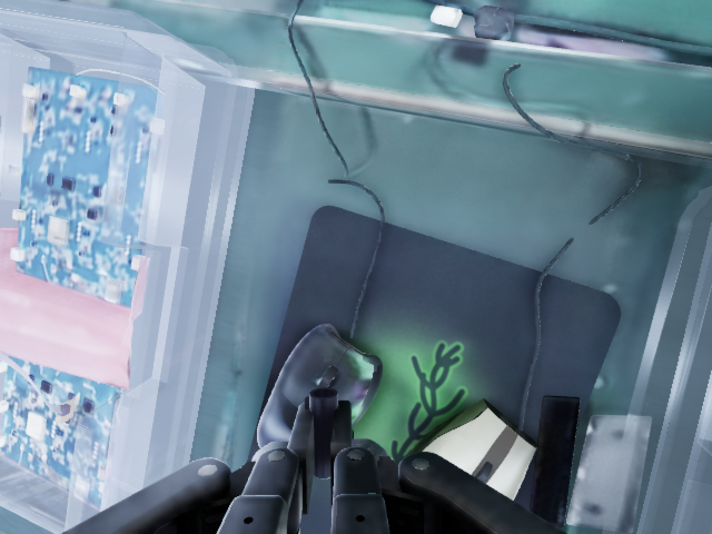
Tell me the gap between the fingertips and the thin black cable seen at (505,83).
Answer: 19.6cm
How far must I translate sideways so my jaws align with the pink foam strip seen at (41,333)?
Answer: 20.1cm to the left
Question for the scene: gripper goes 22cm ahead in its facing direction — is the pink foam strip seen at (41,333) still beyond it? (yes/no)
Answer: no
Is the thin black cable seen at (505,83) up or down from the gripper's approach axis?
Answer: up
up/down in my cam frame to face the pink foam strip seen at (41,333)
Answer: up
